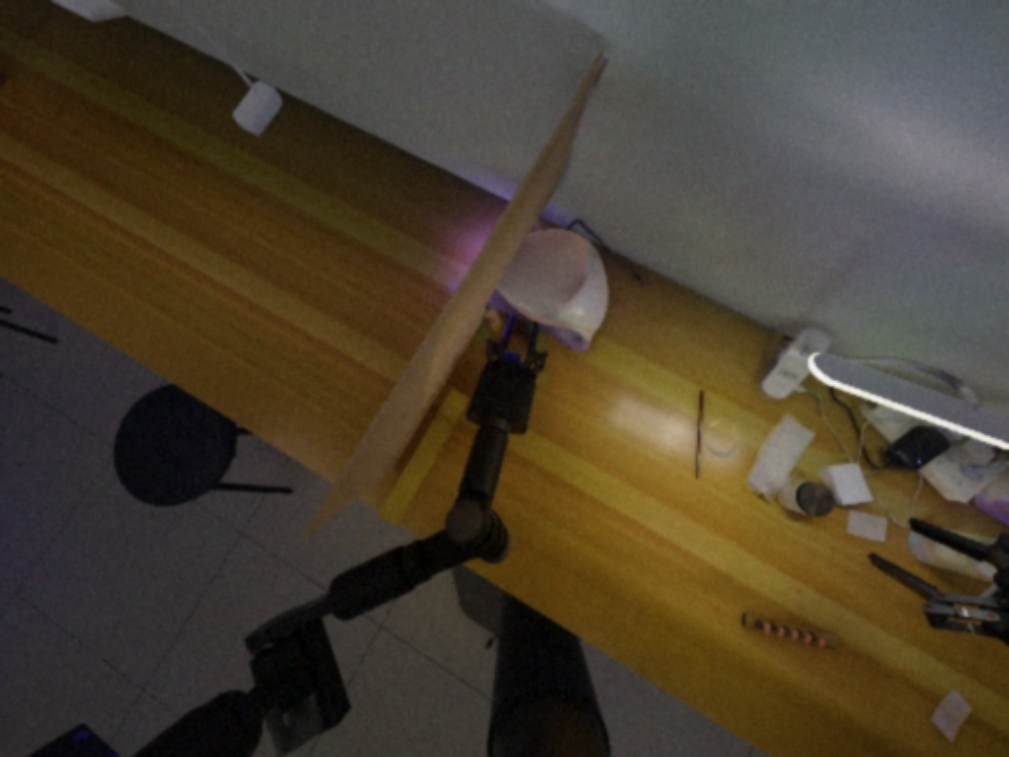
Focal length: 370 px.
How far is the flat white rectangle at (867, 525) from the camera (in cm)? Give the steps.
Physical size ≈ 5.9 cm
Endpoints: (847, 520), (884, 530)
Apparent size = √((884 − 847)² + (530 − 520)²) = 38 px
Depth = focal length × physical size / apparent size = 370 × 5.9 / 38 = 57.4 cm
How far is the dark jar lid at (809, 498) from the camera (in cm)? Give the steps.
Physical size ≈ 5.6 cm
Endpoints: (796, 498), (833, 498)
Apparent size = 833 − 796 = 37 px
Depth = focal length × physical size / apparent size = 370 × 5.6 / 37 = 56.0 cm
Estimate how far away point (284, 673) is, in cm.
46.8
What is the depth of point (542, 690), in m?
0.54
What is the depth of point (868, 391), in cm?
31.5
